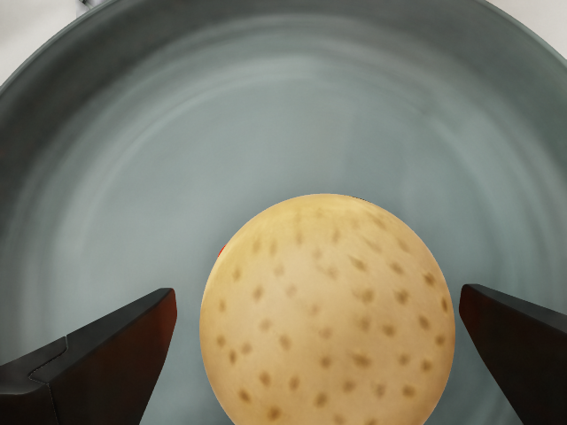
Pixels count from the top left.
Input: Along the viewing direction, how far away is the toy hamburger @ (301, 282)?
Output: Depth: 8.1 cm.
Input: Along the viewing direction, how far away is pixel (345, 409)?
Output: Depth: 7.6 cm.
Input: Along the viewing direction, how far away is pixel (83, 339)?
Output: Depth: 7.2 cm.
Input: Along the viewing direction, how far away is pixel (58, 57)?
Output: Depth: 13.4 cm.
